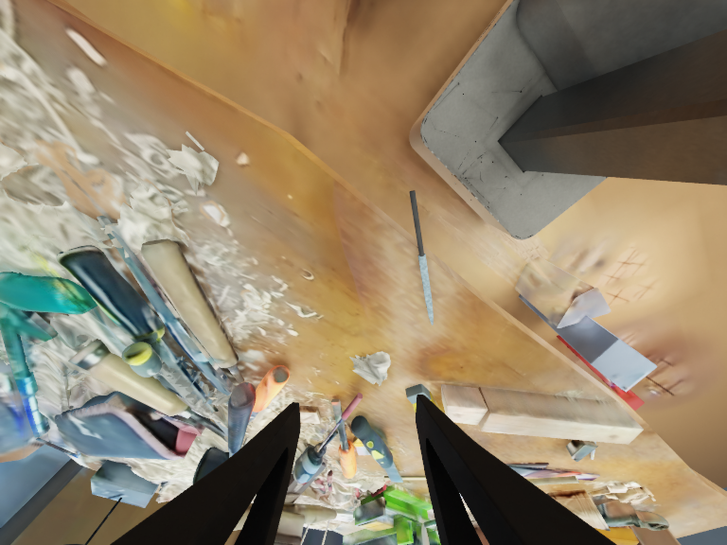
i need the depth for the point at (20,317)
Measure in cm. Approximately 22.3 centimeters.
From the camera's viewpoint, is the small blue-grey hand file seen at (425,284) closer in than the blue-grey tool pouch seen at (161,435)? Yes.
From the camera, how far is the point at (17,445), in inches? Approximately 13.8 inches.
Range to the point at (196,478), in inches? Approximately 12.7 inches.
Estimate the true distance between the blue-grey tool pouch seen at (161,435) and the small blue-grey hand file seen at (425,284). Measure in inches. Approximately 15.8 inches.
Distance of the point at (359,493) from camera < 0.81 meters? Yes.
